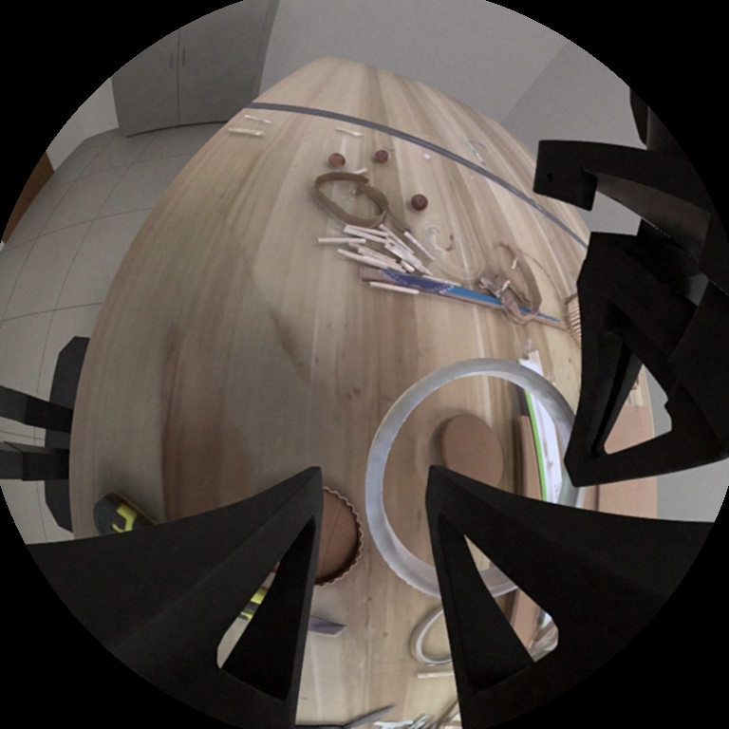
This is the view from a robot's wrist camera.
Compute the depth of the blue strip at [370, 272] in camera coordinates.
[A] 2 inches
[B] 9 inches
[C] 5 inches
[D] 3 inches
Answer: [B] 9 inches
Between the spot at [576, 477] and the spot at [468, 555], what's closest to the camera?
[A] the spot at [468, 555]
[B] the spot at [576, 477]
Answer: [A] the spot at [468, 555]
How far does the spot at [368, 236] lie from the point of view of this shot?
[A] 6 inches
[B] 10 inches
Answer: [B] 10 inches
